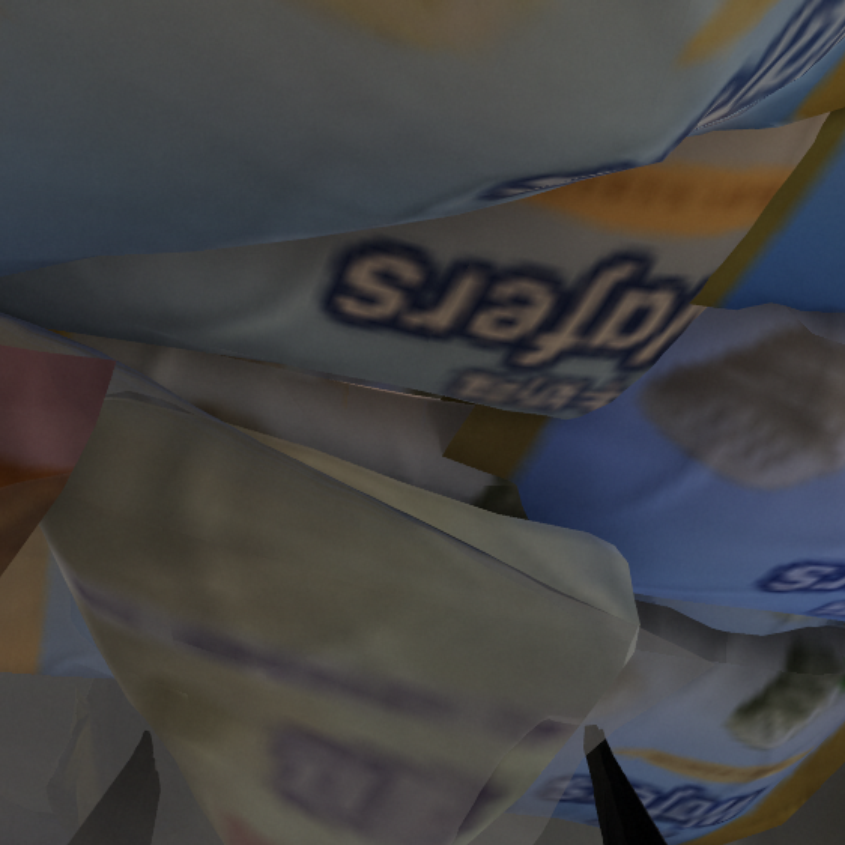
Q: Need the vertical delta between the gripper's pointing axis and point x=770, y=405 in tool coordinates. (in centimeters) Answer in JSON. Use signs: + is up.
A: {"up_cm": 4.5}
Q: Lining up with point x=760, y=296 — what's the left/right and up/down move for the gripper? (in centimeters) Answer in JSON. Use signs: + is right and up.
A: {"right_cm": 4.7, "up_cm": 5.9}
Q: is point x=770, y=405 on the gripper's right side
Answer in JSON.
A: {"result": true}
Q: Left or right of the gripper: point x=726, y=415? Answer in JSON.
A: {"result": "right"}
Q: which way in the cam pic up or down so the jaws face point x=726, y=415
Answer in JSON.
A: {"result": "up"}
